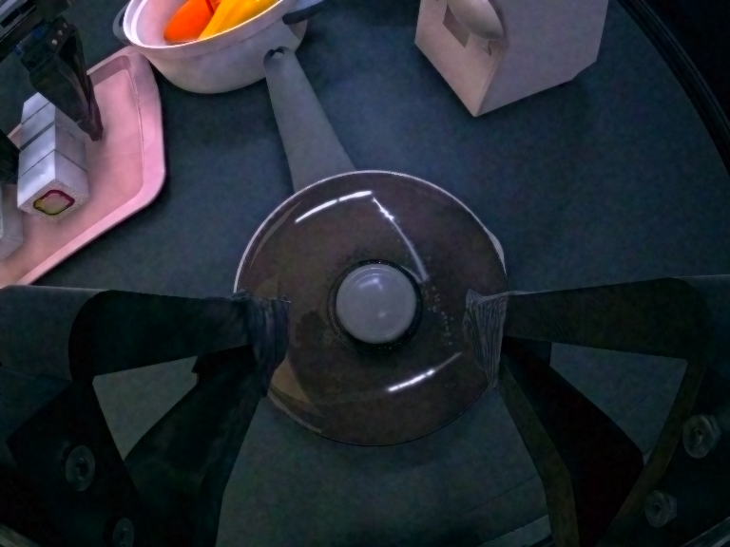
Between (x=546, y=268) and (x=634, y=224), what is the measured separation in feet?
0.259

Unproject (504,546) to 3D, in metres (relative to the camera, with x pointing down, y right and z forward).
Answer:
(0.155, 0.079, 0.156)

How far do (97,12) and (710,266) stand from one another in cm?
57.5

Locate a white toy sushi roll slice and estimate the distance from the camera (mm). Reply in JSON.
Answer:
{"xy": [44, 193], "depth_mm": 153}

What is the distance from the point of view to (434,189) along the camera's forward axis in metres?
0.146

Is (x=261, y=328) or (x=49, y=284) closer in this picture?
(x=261, y=328)

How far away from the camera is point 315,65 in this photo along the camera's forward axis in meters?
0.203

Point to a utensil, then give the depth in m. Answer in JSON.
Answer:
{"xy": [481, 26], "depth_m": 0.111}

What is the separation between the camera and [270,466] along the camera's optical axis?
0.164 metres

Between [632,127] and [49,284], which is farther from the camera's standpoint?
[632,127]

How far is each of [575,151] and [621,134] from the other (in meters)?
0.051

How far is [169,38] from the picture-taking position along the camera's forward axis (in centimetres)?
18.8

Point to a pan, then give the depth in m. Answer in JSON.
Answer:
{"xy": [299, 140], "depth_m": 0.157}

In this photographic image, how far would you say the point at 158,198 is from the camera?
0.616 feet

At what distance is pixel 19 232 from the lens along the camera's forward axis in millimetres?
176

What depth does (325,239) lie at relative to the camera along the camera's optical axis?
139 mm

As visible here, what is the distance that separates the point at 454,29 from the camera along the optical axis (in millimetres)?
170

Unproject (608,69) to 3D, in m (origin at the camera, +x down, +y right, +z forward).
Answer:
(-0.160, 0.191, 0.210)

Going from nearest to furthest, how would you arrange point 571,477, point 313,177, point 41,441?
1. point 41,441
2. point 571,477
3. point 313,177

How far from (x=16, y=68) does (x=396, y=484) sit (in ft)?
1.664
